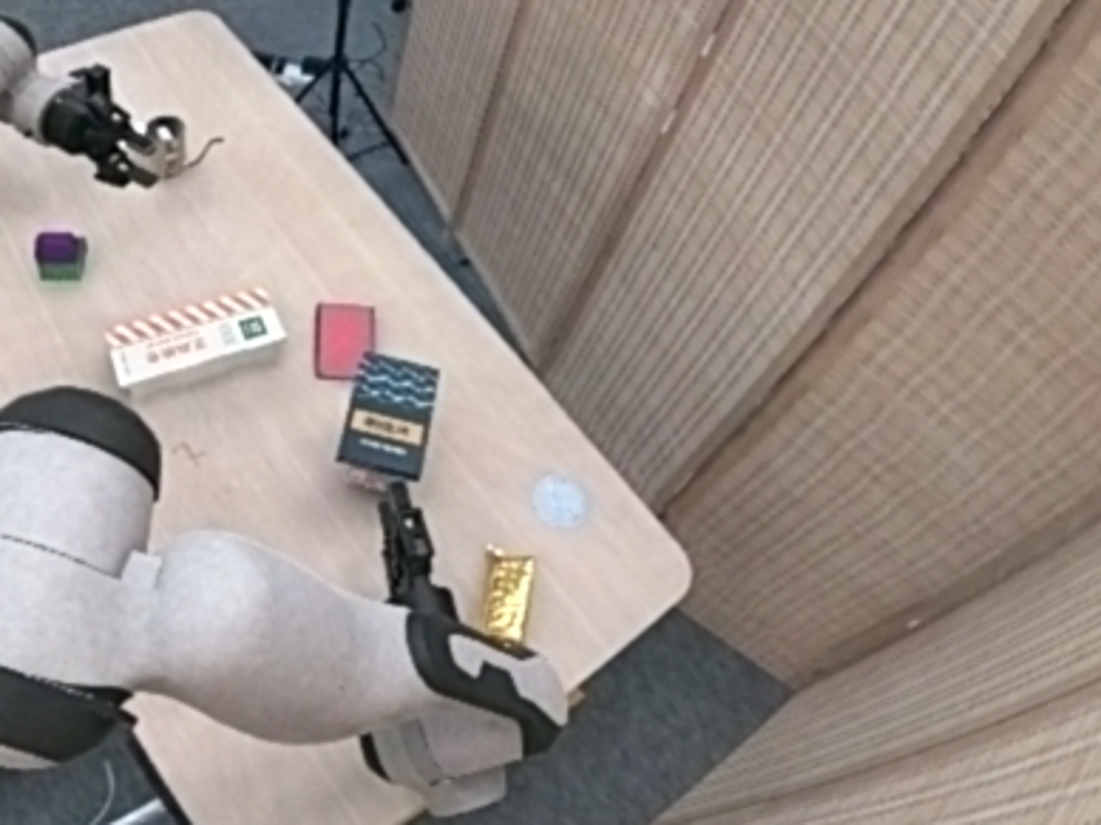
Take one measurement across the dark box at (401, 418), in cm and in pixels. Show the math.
Physical span ≈ 9.6 cm
Opposite edges: (349, 406), (431, 426)
Span in the image = √((431 - 349)² + (426 - 406)²) = 84 px
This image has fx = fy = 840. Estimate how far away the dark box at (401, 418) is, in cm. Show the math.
Distance = focal length · physical span / span in the image = 840 · 9.6 / 84 = 96.0 cm
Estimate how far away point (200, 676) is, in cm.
39.7
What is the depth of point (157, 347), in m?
1.013
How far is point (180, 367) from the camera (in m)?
1.010
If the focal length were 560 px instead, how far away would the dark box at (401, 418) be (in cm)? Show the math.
Distance = focal length · physical span / span in the image = 560 · 9.6 / 84 = 64.0 cm
